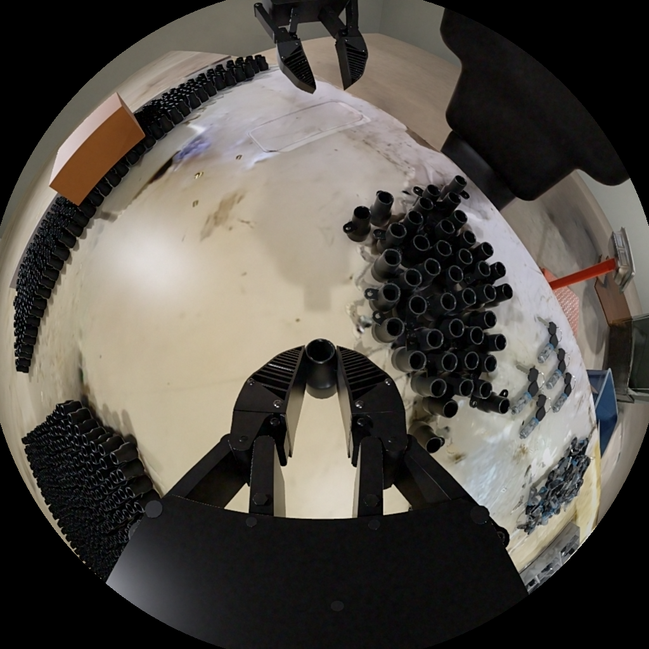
The carton at (141, 134) is at a depth of 226 millimetres.
Along the camera's viewing axis, the black stepped cylinder at (322, 371) is 136 millimetres out.
Pixel (511, 156) sits 209 millimetres from the camera.
The distance separating the black stepped cylinder at (322, 371) and the carton at (141, 134) is roughly 508 millimetres.
